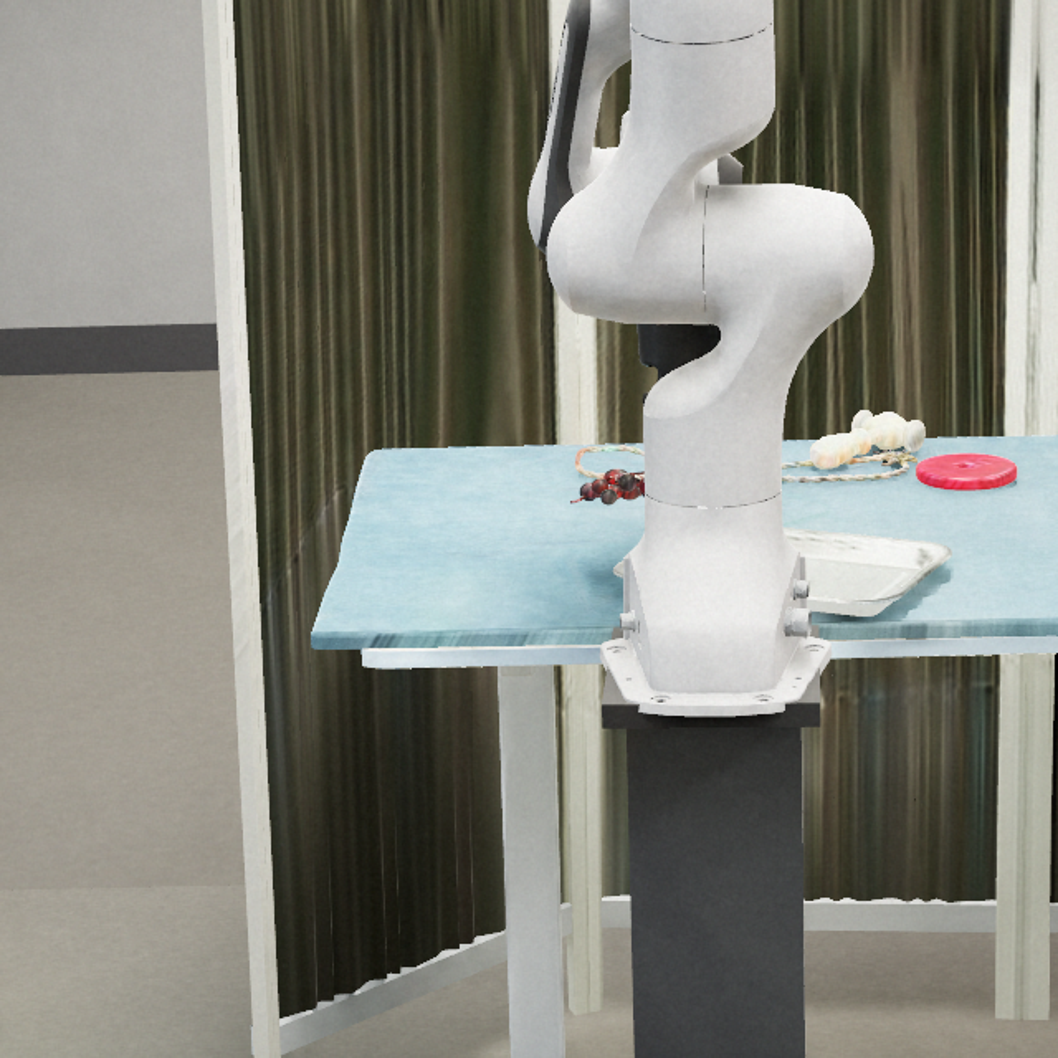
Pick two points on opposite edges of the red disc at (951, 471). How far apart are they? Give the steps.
Actual size ≈ 9.5 cm
Endpoints: (915, 471), (1016, 471)
Size in pixels = 1016 - 915 = 101 px
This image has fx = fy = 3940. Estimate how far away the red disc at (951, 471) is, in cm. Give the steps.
Depth = focal length × actual size / size in pixels = 3940 × 9.5 / 101 = 370.6 cm
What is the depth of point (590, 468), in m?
3.83
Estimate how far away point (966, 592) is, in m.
3.39
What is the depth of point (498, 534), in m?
3.61
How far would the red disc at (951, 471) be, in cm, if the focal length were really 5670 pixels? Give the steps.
Depth = focal length × actual size / size in pixels = 5670 × 9.5 / 101 = 533.3 cm
